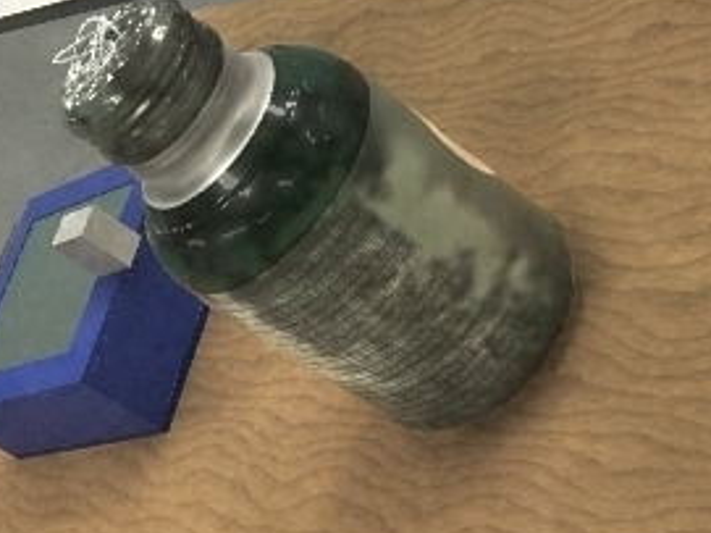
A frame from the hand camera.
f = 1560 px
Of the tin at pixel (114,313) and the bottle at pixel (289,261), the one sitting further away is the tin.
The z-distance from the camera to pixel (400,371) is 37.6 cm.
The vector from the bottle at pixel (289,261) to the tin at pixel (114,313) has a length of 16.7 cm.
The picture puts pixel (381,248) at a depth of 35.4 cm.
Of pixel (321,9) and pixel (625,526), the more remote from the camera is pixel (321,9).
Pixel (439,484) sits 40.0 cm from the camera.
